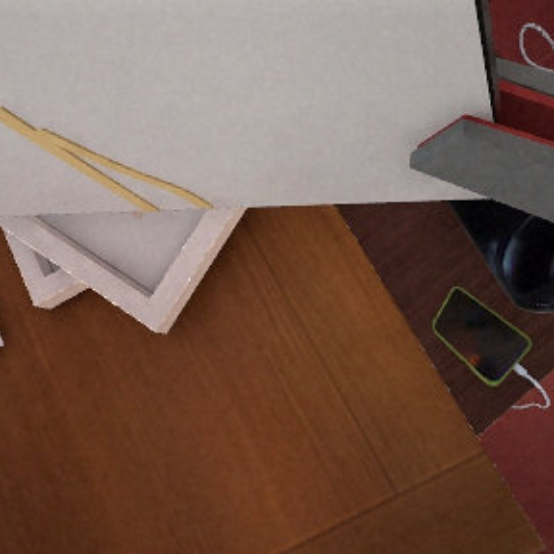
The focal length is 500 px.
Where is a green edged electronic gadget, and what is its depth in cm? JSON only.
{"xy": [468, 337], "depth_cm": 61.5}
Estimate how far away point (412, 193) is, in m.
0.183
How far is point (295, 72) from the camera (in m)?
0.126
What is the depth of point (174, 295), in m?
0.328
